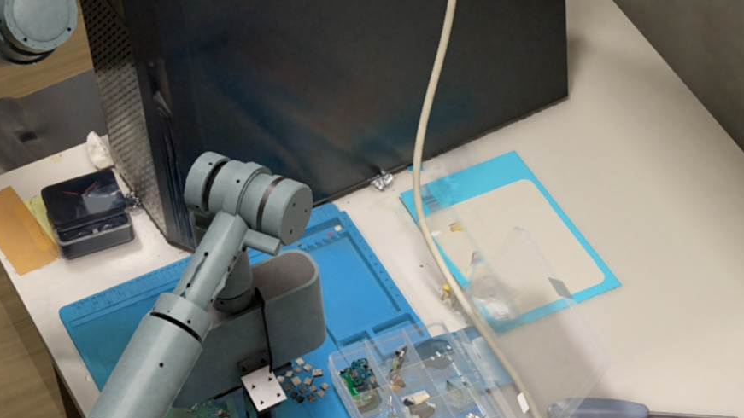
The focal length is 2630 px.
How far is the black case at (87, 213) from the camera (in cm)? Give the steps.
Physical span ~ 7.9 cm
Opposite edges: (49, 226), (126, 202)
Apparent span = sqrt((126 - 49)**2 + (226 - 202)**2) = 81 px
Distance = focal length * physical span / apparent span = 2630 * 7.9 / 81 = 256.5 cm
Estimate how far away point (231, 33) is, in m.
2.381
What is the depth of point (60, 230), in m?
2.579
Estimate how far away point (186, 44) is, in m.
2.365
